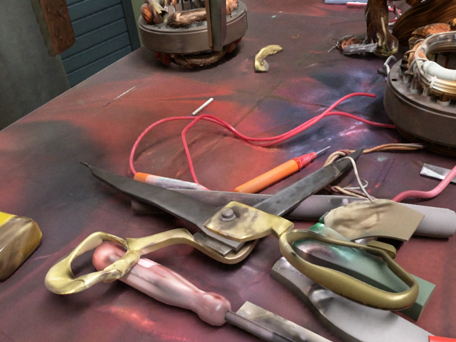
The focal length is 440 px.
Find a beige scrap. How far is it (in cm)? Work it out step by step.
Location: (391, 226)
Opposite edges: (323, 220), (421, 220)
Apparent size = 421 − 323 = 98 px
Real size ≈ 5.6 cm
Depth = focal length × real size / apparent size = 440 × 5.6 / 98 = 25.1 cm
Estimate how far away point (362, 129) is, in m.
0.375
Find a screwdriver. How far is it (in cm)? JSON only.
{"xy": [147, 271], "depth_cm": 24.9}
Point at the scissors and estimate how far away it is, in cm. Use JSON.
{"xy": [237, 222], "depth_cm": 26.0}
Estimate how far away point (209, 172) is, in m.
0.350
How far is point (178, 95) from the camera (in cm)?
46.3
